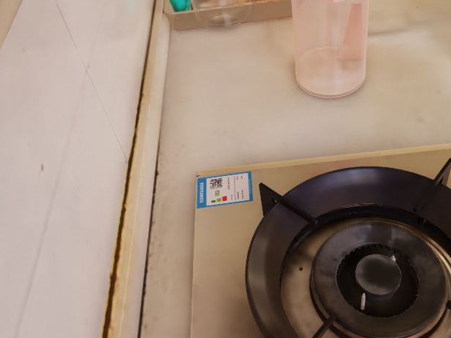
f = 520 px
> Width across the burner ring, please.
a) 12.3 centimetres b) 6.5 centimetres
a)
